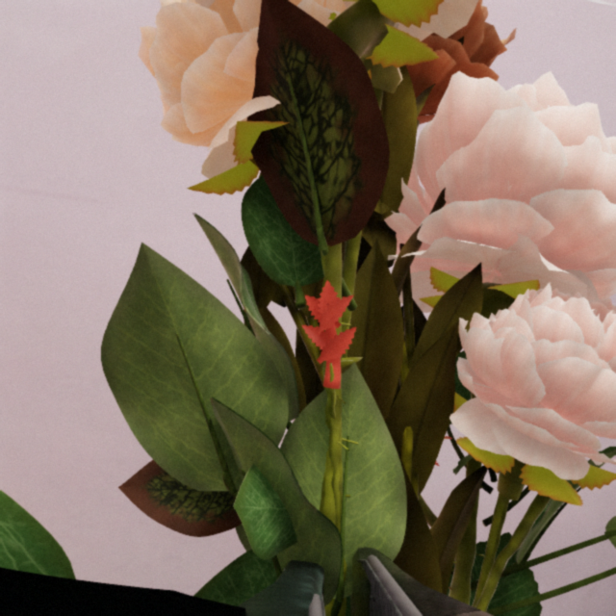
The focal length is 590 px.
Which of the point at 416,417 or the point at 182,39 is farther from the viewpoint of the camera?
the point at 416,417

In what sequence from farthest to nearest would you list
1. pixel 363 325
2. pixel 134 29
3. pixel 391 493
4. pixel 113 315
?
pixel 134 29
pixel 363 325
pixel 391 493
pixel 113 315

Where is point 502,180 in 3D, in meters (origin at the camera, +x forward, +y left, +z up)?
(0.130, -0.043, 0.028)

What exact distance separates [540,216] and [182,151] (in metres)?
0.383

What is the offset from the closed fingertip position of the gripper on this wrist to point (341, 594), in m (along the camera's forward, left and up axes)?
(-0.008, -0.001, -0.008)

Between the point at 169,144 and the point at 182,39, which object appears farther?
the point at 169,144

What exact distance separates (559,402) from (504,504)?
0.037 m

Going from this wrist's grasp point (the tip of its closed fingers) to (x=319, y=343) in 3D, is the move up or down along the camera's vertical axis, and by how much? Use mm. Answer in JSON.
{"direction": "up", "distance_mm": 35}

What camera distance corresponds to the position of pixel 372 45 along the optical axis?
9.7 cm

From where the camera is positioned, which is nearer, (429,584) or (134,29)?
(429,584)

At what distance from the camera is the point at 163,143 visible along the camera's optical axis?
0.459 meters

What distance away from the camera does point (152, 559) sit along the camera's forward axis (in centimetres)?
48.7

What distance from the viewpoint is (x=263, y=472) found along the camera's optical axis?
0.087 metres

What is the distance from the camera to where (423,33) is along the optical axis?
4.29 inches

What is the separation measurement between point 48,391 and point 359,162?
44.7cm

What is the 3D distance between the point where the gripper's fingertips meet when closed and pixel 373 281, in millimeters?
54

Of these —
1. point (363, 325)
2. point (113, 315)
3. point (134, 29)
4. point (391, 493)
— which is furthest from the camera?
point (134, 29)

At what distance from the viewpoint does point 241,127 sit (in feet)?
0.304

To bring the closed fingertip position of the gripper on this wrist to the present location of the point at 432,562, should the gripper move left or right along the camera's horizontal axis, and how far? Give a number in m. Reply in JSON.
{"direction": "right", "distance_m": 0.018}

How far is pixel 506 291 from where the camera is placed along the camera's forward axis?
0.147m

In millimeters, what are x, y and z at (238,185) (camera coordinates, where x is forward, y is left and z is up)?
(115, 14, 24)

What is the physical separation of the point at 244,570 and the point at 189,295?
4.5 cm

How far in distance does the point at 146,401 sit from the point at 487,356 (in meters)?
0.066

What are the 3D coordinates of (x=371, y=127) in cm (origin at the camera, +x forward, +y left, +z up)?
(8.8, -0.9, 2.7)

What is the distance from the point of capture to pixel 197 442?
0.092 metres

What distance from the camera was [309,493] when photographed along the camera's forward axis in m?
0.103

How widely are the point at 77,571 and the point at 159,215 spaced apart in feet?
0.986
